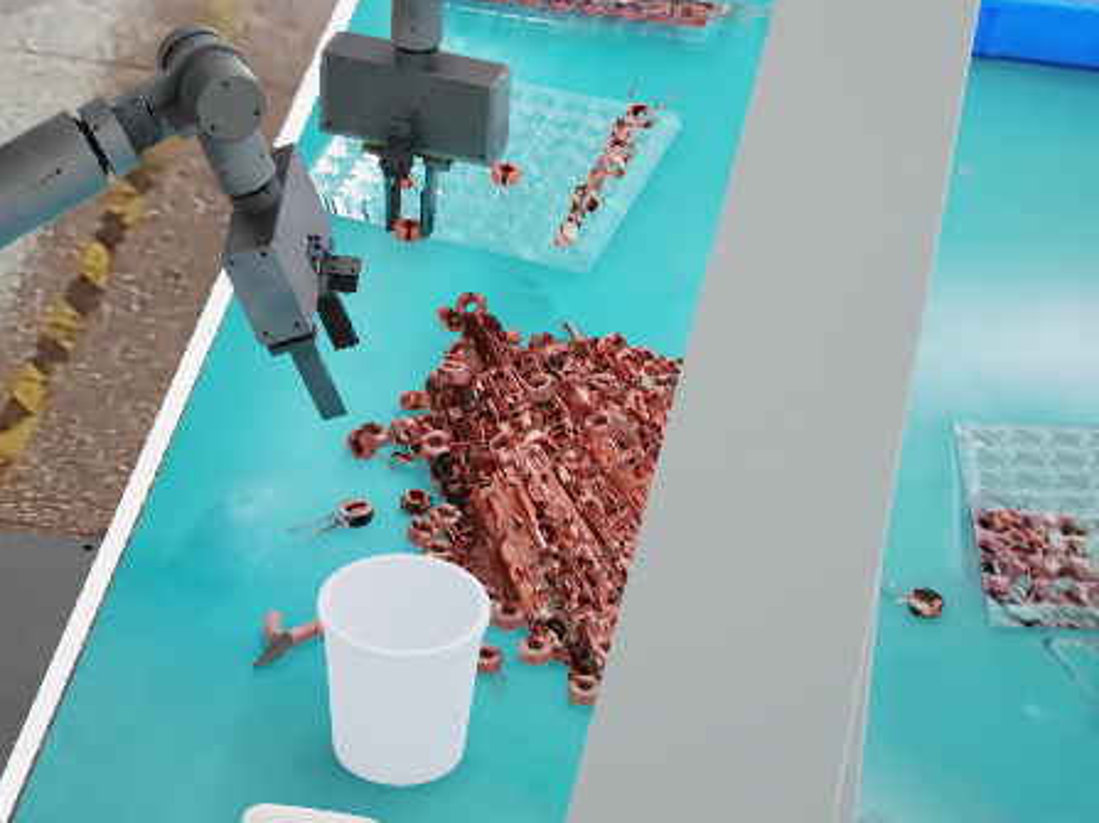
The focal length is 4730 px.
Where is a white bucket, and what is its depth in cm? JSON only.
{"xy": [397, 630], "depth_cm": 363.9}
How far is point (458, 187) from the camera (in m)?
4.32
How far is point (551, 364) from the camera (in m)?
3.99
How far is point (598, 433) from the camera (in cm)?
389.3
